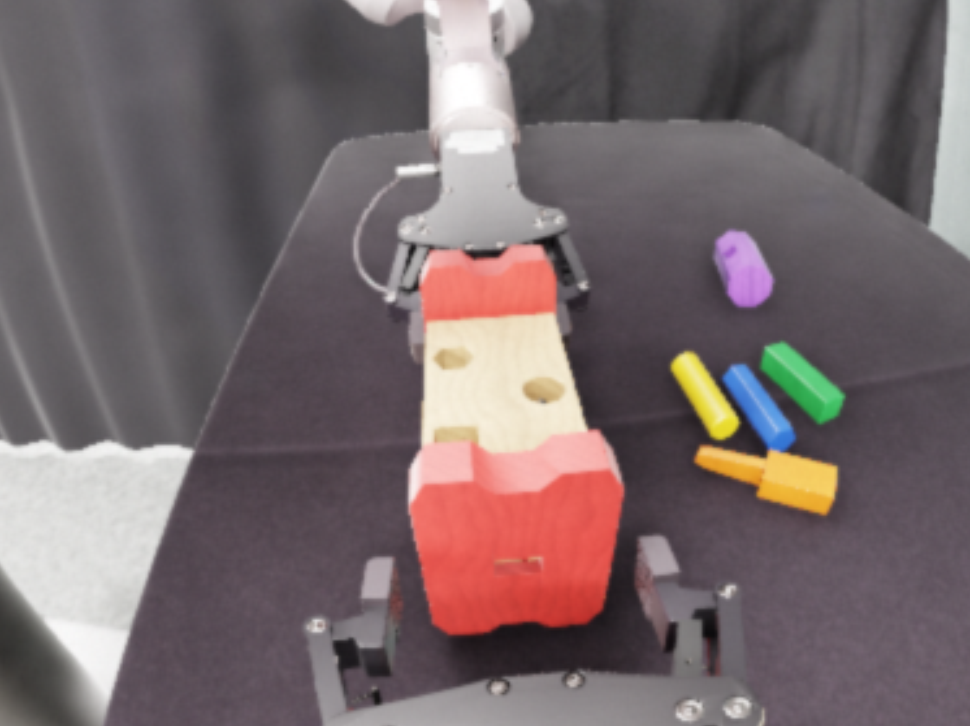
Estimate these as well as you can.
Q1. What direction, left or right, puts the gripper in line with the square peg at x=820, y=396? Reply in plain English.
A1. Right, I think.

Q2. I'm aiming for the red notched block at x=461, y=560: left or right from here? Reply in plain English.
A2. That's left.

Q3. The round peg at x=726, y=420 on the left side of the tool?
A3. No.

Q4. how far in front of the tool tip is the red notched block at x=461, y=560, along the approach
No need to be exact. Reply in plain English.
A4. Approx. 1 cm.

Q5. What translation, sideways and vertical only, points the jaws at pixel x=794, y=618? No need to be exact. Reply in plain English.
A5. Move 11 cm to the right and 5 cm down.

Q6. If I wanted my jaws lined up with pixel x=664, y=446, how far would I slide sideways? No need to be exact. Reply in plain English.
A6. Close to 8 cm to the right.

